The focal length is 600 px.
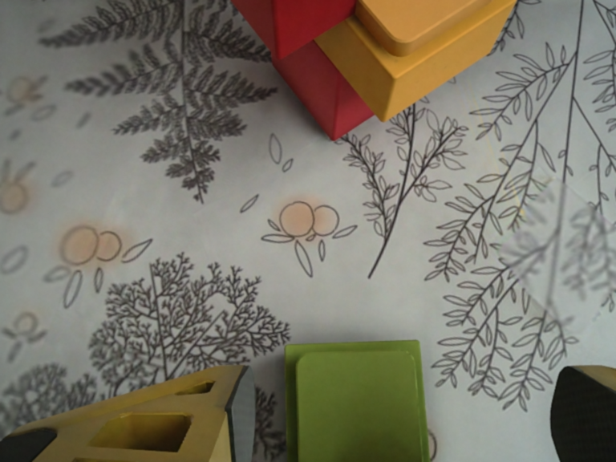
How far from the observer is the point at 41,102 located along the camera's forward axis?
0.18 m

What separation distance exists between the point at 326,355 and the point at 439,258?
49mm

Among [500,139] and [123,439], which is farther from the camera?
[500,139]

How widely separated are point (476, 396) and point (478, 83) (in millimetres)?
91

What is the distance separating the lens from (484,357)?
159mm

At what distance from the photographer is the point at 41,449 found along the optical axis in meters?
0.07

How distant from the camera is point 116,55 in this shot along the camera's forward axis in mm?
182

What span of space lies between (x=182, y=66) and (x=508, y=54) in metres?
0.10

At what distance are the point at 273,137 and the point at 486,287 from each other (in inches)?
2.88

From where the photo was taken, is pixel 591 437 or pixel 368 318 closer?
pixel 591 437

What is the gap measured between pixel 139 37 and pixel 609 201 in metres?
0.15

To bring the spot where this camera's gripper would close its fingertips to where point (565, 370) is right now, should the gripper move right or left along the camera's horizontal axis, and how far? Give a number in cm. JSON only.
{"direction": "right", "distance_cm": 2.6}

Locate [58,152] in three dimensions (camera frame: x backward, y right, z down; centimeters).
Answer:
(-17.3, -7.2, -2.2)

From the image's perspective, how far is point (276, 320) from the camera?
0.16 meters

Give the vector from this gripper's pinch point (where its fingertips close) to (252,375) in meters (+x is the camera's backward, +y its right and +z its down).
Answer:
(0.003, -0.027, -0.004)

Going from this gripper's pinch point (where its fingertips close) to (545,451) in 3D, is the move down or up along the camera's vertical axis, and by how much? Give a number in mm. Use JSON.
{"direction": "down", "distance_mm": 27}

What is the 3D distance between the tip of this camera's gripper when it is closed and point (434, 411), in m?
0.05

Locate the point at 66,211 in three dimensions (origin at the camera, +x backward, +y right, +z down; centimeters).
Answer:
(-16.9, -6.7, -0.5)

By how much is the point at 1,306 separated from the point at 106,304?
28 millimetres

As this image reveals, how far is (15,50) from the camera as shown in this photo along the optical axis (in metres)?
0.18

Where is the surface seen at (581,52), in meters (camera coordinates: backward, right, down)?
(-0.184, 0.083, -0.055)

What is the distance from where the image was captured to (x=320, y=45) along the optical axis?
0.14 metres

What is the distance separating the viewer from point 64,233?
167 millimetres

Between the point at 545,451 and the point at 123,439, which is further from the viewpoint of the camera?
the point at 545,451

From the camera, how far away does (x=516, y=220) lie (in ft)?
0.56

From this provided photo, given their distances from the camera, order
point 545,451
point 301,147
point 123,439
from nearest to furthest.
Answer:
point 123,439, point 545,451, point 301,147

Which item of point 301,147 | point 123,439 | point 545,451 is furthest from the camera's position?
point 301,147
